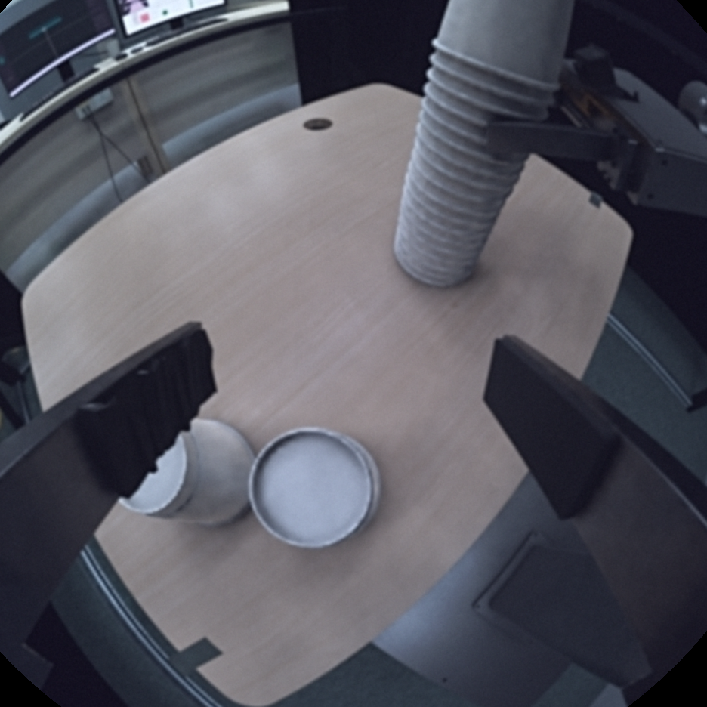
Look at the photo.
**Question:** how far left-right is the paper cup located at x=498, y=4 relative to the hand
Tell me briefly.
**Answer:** Approximately 3.0 inches right.

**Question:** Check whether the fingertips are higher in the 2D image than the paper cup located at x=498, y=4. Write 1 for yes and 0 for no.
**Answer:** 0.

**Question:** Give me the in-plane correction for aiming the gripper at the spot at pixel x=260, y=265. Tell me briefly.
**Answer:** 3.7 inches left and 0.1 inches up, roughly.

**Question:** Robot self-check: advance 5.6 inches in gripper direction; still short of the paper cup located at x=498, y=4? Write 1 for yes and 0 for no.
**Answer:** 0

